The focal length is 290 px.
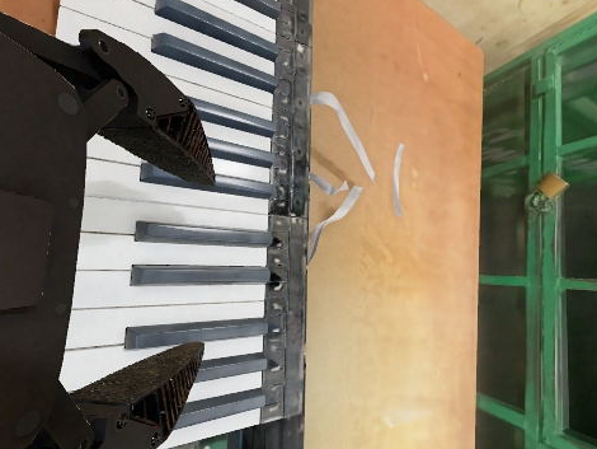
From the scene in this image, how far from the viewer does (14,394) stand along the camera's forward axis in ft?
0.197

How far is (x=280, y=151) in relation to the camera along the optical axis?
25.9 centimetres

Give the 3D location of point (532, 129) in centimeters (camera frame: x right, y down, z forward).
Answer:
(44.3, -17.8, 50.2)

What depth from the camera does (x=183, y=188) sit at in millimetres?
223

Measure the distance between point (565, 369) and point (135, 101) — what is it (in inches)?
24.46

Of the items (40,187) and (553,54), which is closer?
(40,187)

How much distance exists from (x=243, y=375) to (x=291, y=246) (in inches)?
4.25

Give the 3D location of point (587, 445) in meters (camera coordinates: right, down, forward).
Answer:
(0.406, 0.310, 0.345)

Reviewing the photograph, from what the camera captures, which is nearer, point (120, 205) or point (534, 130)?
point (120, 205)

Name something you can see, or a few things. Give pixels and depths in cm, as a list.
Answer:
- brass padlock (549, 190): 44.1 cm
- green metal grille (545, 388): 40.3 cm

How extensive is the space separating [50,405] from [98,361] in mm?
147

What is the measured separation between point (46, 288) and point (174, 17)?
0.782 feet

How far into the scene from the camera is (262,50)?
0.258 metres

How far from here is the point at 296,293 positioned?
0.247 meters

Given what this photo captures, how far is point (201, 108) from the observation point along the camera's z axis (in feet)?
0.744

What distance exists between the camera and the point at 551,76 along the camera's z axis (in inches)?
19.09

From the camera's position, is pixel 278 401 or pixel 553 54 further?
pixel 553 54

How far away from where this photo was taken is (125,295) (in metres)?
0.200
